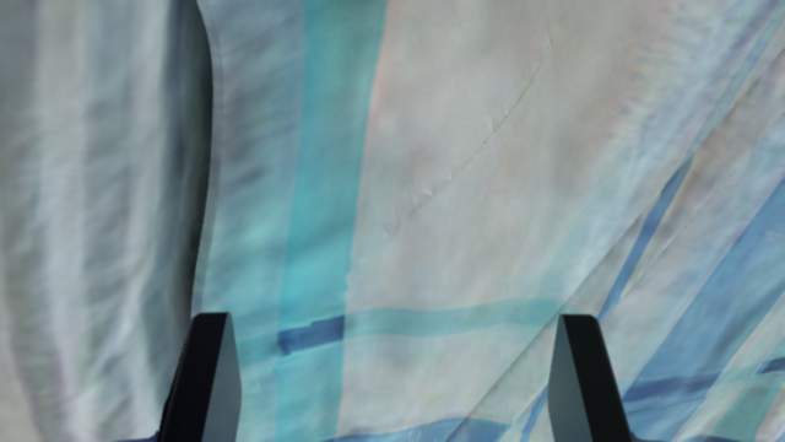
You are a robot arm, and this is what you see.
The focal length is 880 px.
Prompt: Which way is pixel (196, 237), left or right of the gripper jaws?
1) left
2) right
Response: 1

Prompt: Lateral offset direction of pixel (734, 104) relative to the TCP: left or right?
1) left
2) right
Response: 2

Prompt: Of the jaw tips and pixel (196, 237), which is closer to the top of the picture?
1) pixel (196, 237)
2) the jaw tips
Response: 1

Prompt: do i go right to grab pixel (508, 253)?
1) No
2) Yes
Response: 2

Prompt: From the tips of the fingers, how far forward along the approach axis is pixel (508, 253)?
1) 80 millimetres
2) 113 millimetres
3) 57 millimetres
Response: 2

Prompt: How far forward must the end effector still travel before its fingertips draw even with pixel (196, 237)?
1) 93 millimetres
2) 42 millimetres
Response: 1

